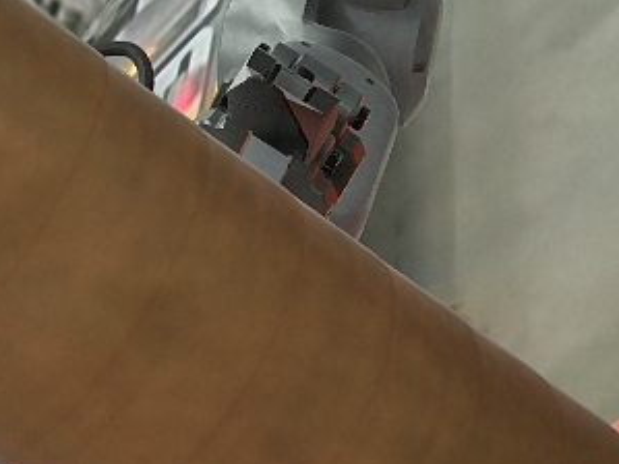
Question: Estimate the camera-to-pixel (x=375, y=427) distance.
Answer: 10.1 inches

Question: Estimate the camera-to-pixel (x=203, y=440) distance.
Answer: 9.6 inches

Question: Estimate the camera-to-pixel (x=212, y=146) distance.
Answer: 10.2 inches

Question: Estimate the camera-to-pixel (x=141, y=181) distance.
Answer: 9.4 inches

